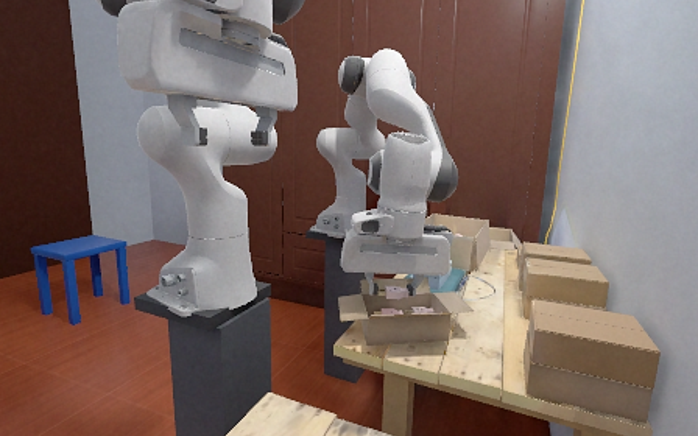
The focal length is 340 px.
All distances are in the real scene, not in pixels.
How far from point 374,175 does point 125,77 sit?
1.319 ft

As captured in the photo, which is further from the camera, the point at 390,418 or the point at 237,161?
the point at 237,161

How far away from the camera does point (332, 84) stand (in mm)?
1649

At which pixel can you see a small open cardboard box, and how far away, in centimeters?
(430,323), 60.3 centimeters

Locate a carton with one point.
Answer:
[606,399]

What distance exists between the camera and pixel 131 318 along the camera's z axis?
6.259 ft

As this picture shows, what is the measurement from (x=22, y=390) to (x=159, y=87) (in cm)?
167.4

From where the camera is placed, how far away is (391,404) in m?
0.62

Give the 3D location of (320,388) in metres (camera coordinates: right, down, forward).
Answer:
(-0.096, 0.635, 1.322)

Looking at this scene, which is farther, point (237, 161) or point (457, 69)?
point (457, 69)

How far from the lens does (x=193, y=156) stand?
618 millimetres

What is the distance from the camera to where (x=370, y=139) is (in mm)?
1153

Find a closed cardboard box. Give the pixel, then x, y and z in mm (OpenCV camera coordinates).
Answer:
(552,284), at (411, 132, 645)

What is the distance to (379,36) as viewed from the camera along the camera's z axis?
1491 mm

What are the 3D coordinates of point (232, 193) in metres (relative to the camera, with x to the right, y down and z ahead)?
(-0.218, -0.049, 0.679)

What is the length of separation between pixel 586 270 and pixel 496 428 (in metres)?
0.72

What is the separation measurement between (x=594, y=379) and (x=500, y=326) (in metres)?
0.23

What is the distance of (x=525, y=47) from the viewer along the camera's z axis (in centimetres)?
125.5

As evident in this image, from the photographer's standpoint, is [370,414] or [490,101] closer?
[370,414]

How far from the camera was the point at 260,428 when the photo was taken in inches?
17.19
